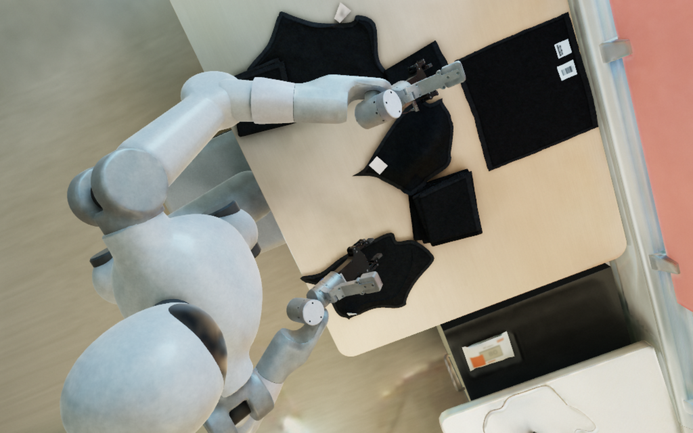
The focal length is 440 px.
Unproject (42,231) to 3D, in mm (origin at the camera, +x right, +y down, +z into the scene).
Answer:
(-1350, 65, 1979)

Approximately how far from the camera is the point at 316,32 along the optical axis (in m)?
1.10

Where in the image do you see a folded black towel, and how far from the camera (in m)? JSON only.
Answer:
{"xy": [453, 218], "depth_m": 1.207}

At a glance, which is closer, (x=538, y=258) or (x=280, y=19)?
(x=280, y=19)

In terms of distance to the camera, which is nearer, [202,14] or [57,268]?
[202,14]

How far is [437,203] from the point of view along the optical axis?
3.927ft

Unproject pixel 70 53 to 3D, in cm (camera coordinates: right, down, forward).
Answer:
(-110.8, -65.4, 178.7)

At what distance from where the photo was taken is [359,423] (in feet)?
7.61

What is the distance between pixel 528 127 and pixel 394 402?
1642 mm

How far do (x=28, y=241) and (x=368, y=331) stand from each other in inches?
64.62

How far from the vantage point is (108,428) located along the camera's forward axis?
445 millimetres

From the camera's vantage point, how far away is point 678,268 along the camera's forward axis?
3.920 ft

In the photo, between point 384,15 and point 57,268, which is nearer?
point 384,15

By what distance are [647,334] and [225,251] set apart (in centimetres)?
139.7

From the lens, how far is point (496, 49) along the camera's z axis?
1136mm

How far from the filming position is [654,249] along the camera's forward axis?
1.25 meters

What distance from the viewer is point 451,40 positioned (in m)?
1.13

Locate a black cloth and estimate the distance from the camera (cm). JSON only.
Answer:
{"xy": [529, 81], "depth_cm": 116.0}

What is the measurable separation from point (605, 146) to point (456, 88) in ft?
1.51
